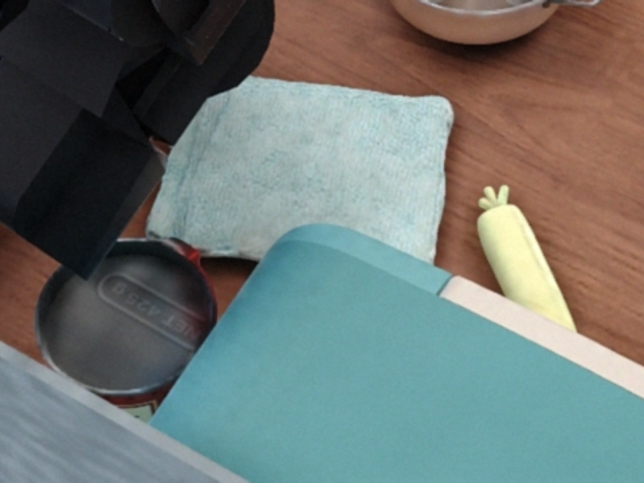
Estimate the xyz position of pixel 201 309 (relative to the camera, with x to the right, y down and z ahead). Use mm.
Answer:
(-44, 25, 601)

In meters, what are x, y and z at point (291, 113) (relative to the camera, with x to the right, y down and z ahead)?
(-0.013, -0.057, 0.729)

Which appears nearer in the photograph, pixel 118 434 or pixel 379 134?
pixel 118 434

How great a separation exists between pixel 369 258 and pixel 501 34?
26.0 centimetres

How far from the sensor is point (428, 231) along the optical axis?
0.693m

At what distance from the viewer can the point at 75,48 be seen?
0.518 metres

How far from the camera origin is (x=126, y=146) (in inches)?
21.12

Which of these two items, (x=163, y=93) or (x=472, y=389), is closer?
(x=472, y=389)

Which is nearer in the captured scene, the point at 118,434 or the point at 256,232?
the point at 118,434

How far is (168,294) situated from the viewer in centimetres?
60.5

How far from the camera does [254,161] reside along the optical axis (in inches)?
28.18

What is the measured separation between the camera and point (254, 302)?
1.699 ft

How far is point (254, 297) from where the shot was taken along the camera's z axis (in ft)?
1.707

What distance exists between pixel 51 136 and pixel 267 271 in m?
0.080

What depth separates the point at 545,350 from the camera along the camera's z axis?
0.499 meters

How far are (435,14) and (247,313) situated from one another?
0.886 ft

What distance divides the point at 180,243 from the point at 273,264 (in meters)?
0.089
